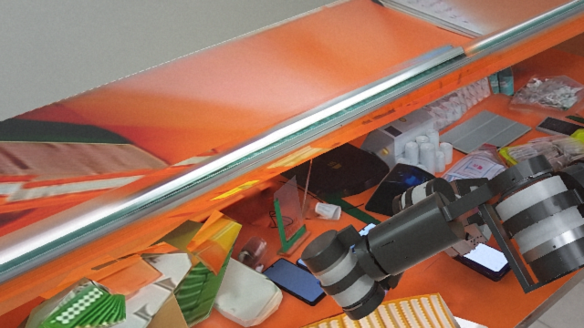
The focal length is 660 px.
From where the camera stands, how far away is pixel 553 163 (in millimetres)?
1809

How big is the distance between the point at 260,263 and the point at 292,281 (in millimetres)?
96

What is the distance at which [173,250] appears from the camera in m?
1.419

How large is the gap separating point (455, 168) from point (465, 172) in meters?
0.040

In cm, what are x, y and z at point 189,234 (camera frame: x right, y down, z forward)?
(-22.8, 15.7, 146.2)

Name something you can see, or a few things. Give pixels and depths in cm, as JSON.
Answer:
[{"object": "clear acrylic sign", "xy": [292, 233], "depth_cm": 166.8}, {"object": "orange folded sheet", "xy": [213, 237], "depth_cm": 143.4}, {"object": "clear plastic cup", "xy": [252, 246], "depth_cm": 160.5}]

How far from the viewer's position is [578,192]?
900mm

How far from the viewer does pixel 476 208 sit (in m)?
0.953

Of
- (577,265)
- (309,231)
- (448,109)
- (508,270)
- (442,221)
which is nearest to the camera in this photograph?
(577,265)

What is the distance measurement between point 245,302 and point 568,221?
2.639ft

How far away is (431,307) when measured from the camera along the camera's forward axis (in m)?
1.295

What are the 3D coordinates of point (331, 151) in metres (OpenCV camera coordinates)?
(0.120, -0.037, 1.983)

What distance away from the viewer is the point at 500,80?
230.2 centimetres

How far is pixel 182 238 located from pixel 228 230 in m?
0.106

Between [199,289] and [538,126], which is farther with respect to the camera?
[538,126]

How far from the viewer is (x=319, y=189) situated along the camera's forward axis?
182.8cm

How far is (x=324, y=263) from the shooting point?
1.027 metres

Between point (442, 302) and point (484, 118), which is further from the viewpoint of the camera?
point (484, 118)
